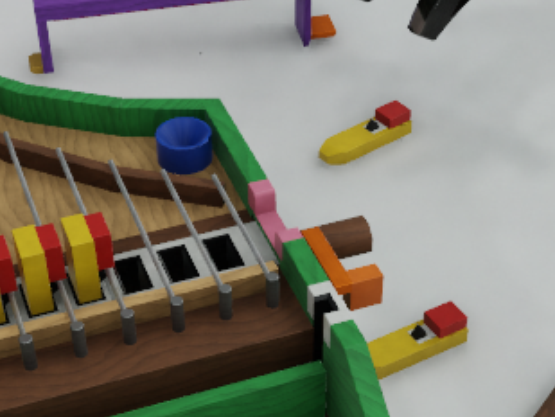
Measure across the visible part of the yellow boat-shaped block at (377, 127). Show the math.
Real span ≈ 5.7 cm
Opposite edges: (318, 156), (410, 112)
Apparent span = sqrt((410 - 318)^2 + (156 - 112)^2) = 102 px
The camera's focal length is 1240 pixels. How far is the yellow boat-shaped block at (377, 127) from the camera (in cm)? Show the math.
Depth = focal length * real span / apparent span = 1240 * 5.7 / 102 = 69.3 cm
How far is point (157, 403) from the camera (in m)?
0.42
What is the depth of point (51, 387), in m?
0.40
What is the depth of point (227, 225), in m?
0.46
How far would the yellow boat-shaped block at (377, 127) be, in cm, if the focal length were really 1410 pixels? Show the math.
Depth = focal length * real span / apparent span = 1410 * 5.7 / 102 = 78.8 cm
